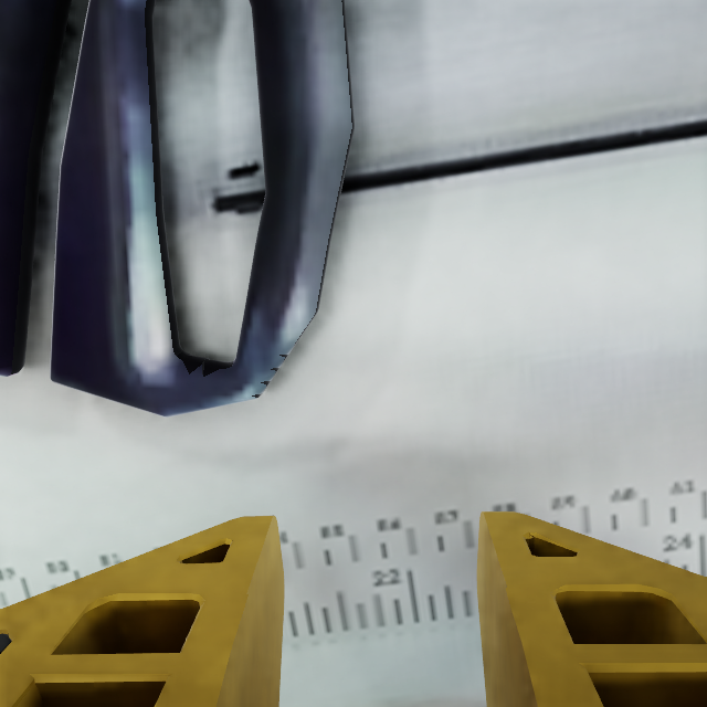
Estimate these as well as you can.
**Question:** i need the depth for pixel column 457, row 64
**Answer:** 11.3 centimetres

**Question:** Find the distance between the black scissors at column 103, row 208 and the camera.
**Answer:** 10.9 centimetres

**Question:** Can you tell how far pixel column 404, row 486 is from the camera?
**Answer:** 13.2 centimetres

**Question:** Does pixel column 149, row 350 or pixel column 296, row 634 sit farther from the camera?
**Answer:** pixel column 296, row 634

